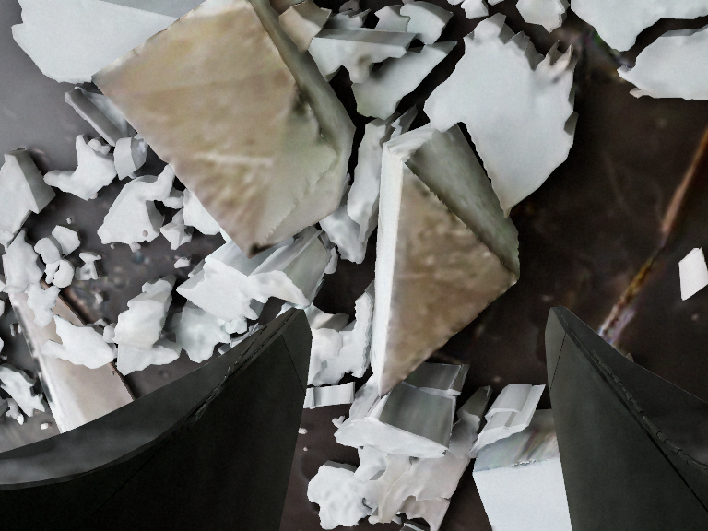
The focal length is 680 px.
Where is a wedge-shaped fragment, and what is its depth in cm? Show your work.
Position in the image: (436, 285)
Edge pixels: (376, 258), (519, 267)
Span in the image = √((519 − 376)² + (267 − 258)²) = 143 px
Actual span ≈ 4.1 cm
Distance from the camera = focal length × actual span ÷ span in the image = 680 × 4.1 ÷ 143 = 19.5 cm
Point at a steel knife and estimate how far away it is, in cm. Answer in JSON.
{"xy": [65, 382], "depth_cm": 23.0}
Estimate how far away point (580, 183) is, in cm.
20.8
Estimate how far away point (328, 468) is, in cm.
23.6
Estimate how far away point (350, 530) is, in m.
0.25
